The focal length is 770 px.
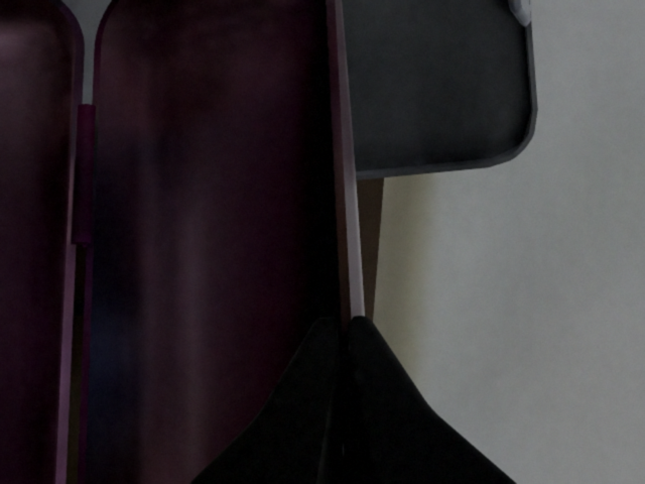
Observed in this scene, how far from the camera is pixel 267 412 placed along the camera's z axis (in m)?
0.082

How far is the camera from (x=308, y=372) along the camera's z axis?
0.093 m

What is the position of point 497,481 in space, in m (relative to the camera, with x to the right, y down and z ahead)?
(0.015, 0.021, 0.066)

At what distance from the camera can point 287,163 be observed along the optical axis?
5.39 inches

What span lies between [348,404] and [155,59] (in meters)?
0.080

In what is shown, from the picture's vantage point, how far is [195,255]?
0.142 meters

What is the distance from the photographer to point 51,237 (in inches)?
5.87

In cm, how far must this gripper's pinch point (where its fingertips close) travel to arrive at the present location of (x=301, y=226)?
2.6

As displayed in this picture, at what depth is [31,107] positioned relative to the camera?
0.510 ft

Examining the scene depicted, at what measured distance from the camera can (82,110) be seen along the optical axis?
0.140 m

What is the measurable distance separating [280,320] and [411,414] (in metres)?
0.055

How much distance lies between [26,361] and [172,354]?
0.028 m

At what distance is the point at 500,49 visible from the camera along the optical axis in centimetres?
19.8

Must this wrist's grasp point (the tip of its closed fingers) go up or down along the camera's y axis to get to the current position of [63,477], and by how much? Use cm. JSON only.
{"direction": "down", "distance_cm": 2.2}

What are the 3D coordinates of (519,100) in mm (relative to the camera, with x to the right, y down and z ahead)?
(51, -36, 198)

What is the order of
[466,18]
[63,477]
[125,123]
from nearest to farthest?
[63,477] → [125,123] → [466,18]

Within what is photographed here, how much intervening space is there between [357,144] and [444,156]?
0.025 m

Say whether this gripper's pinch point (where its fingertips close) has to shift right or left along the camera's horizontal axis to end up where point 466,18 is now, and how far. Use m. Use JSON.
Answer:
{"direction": "right", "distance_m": 0.034}

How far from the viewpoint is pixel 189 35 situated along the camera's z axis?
148 mm

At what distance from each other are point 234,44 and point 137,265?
0.045 metres

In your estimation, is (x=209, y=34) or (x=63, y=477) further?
(x=209, y=34)

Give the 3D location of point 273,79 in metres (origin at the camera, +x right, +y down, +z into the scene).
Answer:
(-0.009, -0.030, 0.140)

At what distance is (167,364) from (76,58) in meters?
0.059

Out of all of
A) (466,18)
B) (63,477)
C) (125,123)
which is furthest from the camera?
(466,18)

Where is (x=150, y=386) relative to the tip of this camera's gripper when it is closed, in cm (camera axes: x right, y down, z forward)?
(-3.4, 0.9, 1.9)

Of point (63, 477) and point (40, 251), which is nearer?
point (63, 477)
